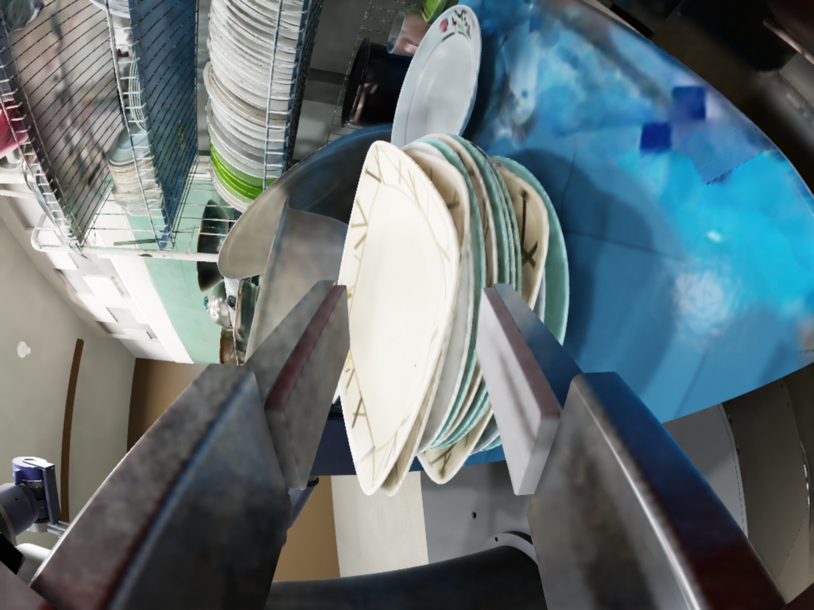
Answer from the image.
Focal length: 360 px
**Question:** How should I move — left/right, up/down — so the gripper aims at the oval plate at [451, 41]? Reply in plain English.
**Answer:** Centering the claw on the oval plate at [451, 41] means moving it 1.6 in right and 7.2 in up.

**Question:** tool tip to the square cream plate at [390, 225], distance please
Reply in plain English.
**Answer:** The square cream plate at [390, 225] sits 7.7 in from the gripper's fingertips.

**Question:** I need to center on the spot at [704, 264]. Shift left or right? Reply in plain English.
**Answer:** To line up with the spot at [704, 264], the gripper must shift right.

**Question:** How much higher or lower than the tool line is the spot at [769, 423], as seen by the wrist camera? Reply in plain English.
**Answer:** In the wrist view, the vertical jog that puts the tool tip in line with the spot at [769, 423] is 5.7 in down.

**Question:** From the fingertips, how far forward (along the gripper axis) is the oval plate at [451, 41]? Reply in plain English.
**Answer:** To be level with the oval plate at [451, 41], the gripper must still advance 13.2 in.

